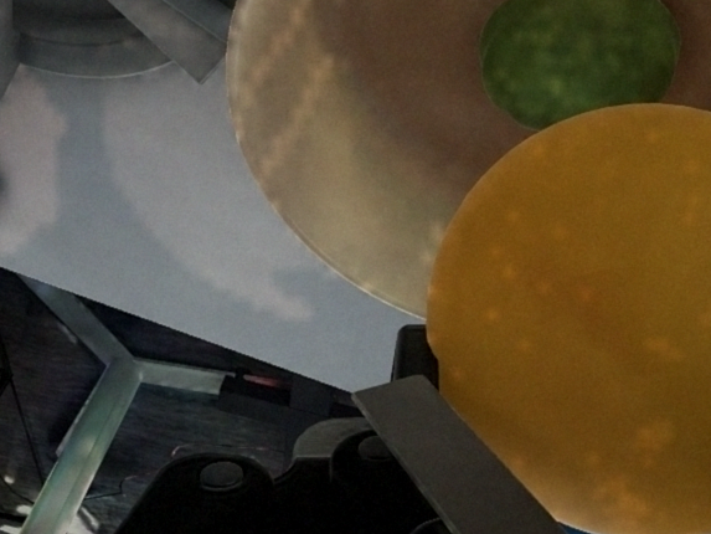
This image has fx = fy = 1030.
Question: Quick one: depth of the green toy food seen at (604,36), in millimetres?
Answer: 220 millimetres.

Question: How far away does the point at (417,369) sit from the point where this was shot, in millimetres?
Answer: Looks like 148 millimetres.

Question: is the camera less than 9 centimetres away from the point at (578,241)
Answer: no

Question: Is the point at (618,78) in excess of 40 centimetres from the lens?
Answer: no

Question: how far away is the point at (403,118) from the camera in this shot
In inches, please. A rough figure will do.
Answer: The point at (403,118) sits about 11 inches away.

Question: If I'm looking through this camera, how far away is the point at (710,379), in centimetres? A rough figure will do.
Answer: The point at (710,379) sits about 12 centimetres away.

